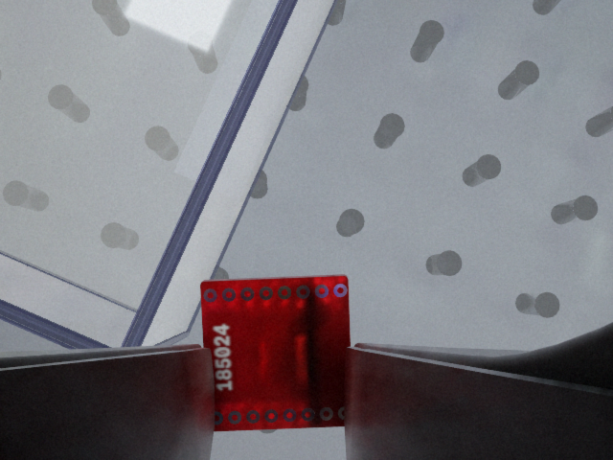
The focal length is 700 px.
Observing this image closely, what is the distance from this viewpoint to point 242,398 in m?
0.093

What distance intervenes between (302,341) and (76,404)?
0.053 m

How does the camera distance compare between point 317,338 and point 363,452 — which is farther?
point 317,338

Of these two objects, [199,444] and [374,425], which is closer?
[374,425]

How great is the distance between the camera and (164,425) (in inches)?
2.49

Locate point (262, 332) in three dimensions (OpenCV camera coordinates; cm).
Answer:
(-0.6, 1.4, 9.3)

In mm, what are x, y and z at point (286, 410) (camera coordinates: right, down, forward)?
(-3, 24, 93)

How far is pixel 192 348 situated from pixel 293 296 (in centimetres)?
1.6

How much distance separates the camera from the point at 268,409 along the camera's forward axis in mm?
93

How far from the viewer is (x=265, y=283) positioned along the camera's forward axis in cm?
9.2

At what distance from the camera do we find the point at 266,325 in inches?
3.64

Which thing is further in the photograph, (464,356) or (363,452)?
(363,452)

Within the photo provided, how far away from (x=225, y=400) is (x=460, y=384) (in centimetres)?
6.6

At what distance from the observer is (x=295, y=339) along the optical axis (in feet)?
0.304

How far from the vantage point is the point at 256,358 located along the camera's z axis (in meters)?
0.093

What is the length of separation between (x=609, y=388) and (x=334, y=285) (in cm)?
7.3

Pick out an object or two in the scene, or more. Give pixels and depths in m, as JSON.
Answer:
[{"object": "red circuit board", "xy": [291, 329], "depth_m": 0.093}]

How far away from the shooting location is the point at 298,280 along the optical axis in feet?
0.302
